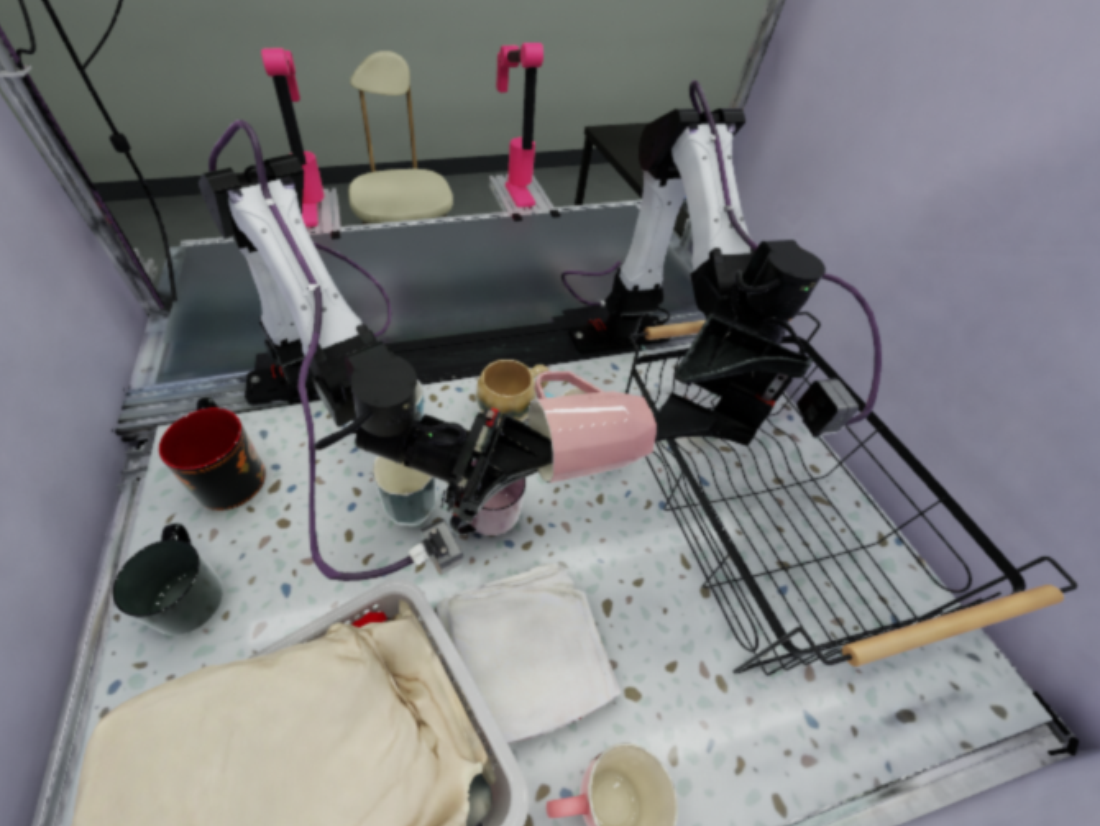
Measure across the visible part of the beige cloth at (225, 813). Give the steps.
Real size ~ 31.2 cm
Opposite edges: (73, 813), (467, 813)
Apparent size = 467 - 73 = 394 px
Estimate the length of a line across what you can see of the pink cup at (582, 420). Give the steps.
Real size ~ 12.0 cm
Opposite edges: (533, 429), (649, 408)
Apparent size = sqrt((649 - 533)**2 + (429 - 408)**2) = 118 px
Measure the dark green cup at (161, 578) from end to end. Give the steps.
Real size ~ 11.9 cm
Opposite edges: (136, 551), (204, 624)
Apparent size = sqrt((204 - 136)**2 + (624 - 551)**2) = 100 px
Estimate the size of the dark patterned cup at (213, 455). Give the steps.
Real size ~ 15.0 cm
Opposite edges: (179, 418), (252, 497)
Apparent size = sqrt((252 - 179)**2 + (497 - 418)**2) = 108 px
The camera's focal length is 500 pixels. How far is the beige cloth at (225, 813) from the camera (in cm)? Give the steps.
Distance = focal length * real size / apparent size = 500 * 31.2 / 394 = 39.6 cm
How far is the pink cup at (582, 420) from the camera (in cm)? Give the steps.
Distance = focal length * real size / apparent size = 500 * 12.0 / 118 = 50.8 cm
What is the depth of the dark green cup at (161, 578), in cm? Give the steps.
Distance = focal length * real size / apparent size = 500 * 11.9 / 100 = 59.5 cm
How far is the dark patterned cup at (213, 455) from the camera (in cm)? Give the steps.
Distance = focal length * real size / apparent size = 500 * 15.0 / 108 = 69.4 cm
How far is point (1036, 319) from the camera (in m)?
0.589
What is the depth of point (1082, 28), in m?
0.519
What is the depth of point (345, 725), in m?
0.456
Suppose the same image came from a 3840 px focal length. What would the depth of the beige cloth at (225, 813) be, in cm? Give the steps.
Distance = focal length * real size / apparent size = 3840 * 31.2 / 394 = 304.1 cm
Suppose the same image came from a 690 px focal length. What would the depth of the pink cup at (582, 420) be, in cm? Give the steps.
Distance = focal length * real size / apparent size = 690 * 12.0 / 118 = 70.2 cm
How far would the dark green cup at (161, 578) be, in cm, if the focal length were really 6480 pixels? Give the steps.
Distance = focal length * real size / apparent size = 6480 * 11.9 / 100 = 771.1 cm
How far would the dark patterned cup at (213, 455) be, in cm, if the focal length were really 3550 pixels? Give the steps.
Distance = focal length * real size / apparent size = 3550 * 15.0 / 108 = 493.1 cm
